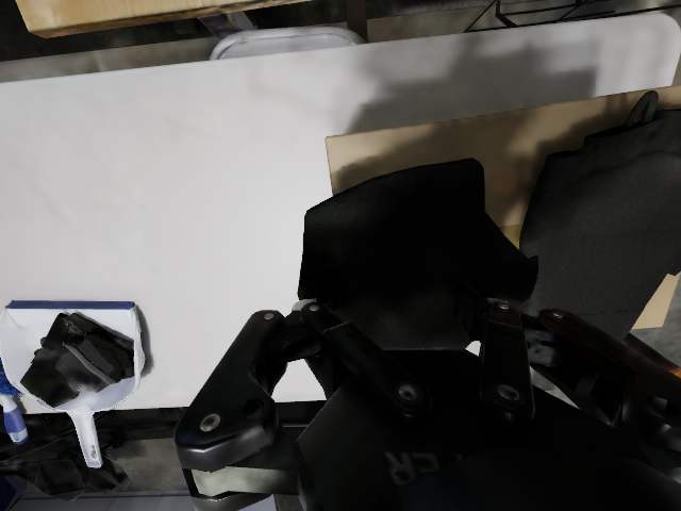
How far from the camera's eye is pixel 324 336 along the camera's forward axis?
9.6 cm

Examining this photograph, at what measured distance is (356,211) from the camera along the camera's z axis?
0.14 meters

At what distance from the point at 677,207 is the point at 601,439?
0.21 m

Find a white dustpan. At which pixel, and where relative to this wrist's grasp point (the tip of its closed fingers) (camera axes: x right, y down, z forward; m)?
[16,334], offset (-0.622, 0.127, 0.317)

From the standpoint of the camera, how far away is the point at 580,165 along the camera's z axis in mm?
164

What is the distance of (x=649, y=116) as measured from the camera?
0.15 m

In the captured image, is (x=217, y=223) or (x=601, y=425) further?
(x=217, y=223)

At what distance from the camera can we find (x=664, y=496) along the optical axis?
0.03 m

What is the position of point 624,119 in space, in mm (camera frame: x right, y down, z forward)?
(191, -92, 180)

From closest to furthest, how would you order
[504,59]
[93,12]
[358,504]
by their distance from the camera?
[358,504], [504,59], [93,12]

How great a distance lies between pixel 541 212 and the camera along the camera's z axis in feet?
0.59

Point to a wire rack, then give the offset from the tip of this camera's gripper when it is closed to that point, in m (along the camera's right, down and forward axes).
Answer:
(503, 17), offset (0.449, -0.716, 0.612)

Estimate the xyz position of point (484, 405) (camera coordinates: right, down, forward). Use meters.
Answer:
(0.037, 0.038, 0.068)

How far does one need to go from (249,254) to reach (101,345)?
1.023 ft

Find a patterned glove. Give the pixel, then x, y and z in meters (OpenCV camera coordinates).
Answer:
(78, 322), at (-0.460, 0.116, 0.467)

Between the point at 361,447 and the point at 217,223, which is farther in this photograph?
the point at 217,223

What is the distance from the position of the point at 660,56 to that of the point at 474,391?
0.54m

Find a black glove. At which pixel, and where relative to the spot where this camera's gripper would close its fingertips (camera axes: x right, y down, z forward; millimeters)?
(592,268), offset (154, -8, 26)

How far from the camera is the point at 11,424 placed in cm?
55.6

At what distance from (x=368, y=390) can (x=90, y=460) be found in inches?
30.27

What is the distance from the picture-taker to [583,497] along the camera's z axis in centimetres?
3.2
